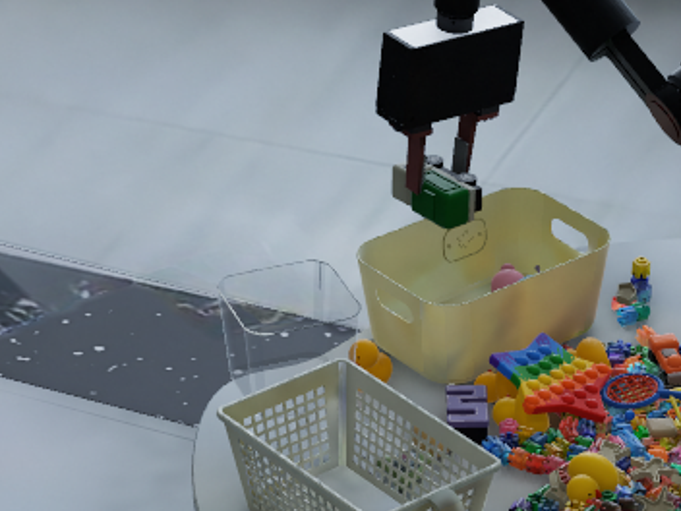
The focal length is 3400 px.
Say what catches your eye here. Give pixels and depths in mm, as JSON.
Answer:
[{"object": "blue racket toy", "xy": [629, 405], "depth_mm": 3325}]

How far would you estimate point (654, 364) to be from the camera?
3.400 metres

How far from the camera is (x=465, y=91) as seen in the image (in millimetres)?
3273

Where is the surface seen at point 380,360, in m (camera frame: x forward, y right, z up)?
(3.394, 0.039, -0.105)

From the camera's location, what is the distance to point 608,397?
3344 millimetres

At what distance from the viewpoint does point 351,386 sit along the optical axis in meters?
3.243

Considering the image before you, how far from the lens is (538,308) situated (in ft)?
11.200

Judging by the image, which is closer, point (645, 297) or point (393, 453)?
point (393, 453)

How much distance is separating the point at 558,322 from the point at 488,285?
146 millimetres

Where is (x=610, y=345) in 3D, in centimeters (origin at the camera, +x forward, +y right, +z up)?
(345.4, 27.3, -9.1)

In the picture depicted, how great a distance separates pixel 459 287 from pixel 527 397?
28.4cm

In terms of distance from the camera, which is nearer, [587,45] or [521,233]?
[587,45]

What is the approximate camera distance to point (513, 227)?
3.562 meters

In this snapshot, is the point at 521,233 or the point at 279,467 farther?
the point at 521,233

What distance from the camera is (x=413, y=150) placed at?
3.297 m

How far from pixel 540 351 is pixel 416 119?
28.0cm

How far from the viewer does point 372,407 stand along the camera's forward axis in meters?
3.222

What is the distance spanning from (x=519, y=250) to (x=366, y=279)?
22.2cm
